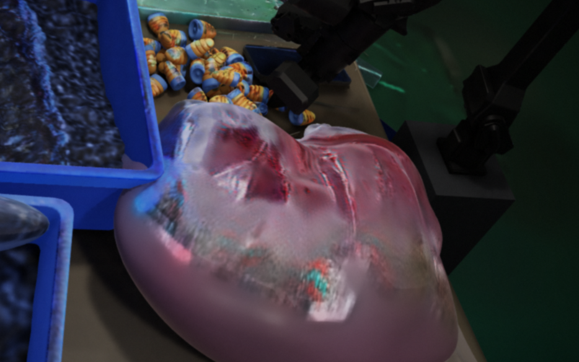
Which lies at the greater depth: point <10, 66> or point <70, 224>?
Answer: point <10, 66>
Which lies at the greater depth: point <295, 176> or point <369, 77>?
Answer: point <369, 77>
Estimate depth: point <467, 110>. Answer in feet. Just the number.
Answer: 4.3
distance from camera to point <477, 83>, in feet? Just the number.
Answer: 4.3
Quick one: depth of point <56, 13>, in feet? Just the number.
Answer: 4.0
What's the as-the-crow-flies distance from point <477, 83> to point <56, 13>, in feet? Just the number.
Answer: 1.8
